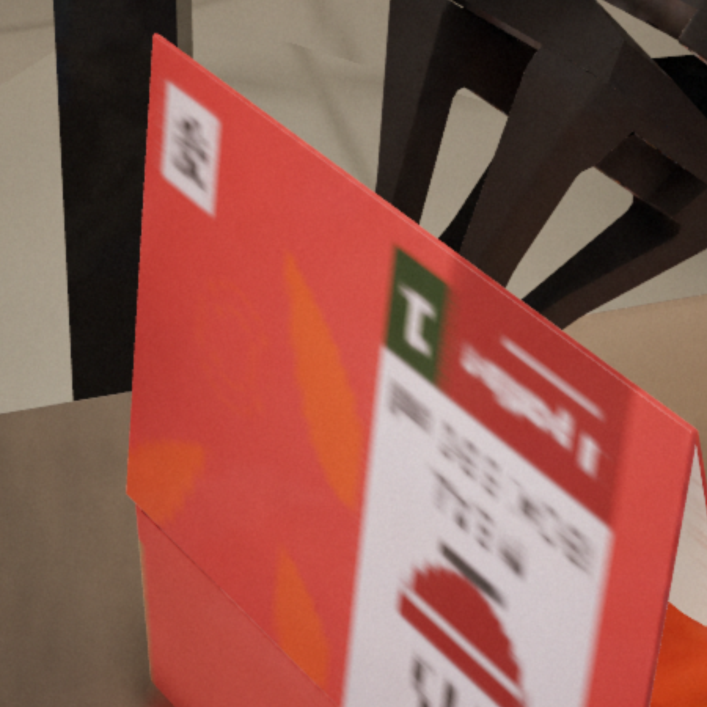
From the look of it, pixel (699, 696) is 52.7 cm from the camera.
Of pixel (115, 57) and pixel (227, 98), nearest the camera position is pixel (227, 98).
Pixel (14, 632) appears at a camera distance of 61.7 cm.
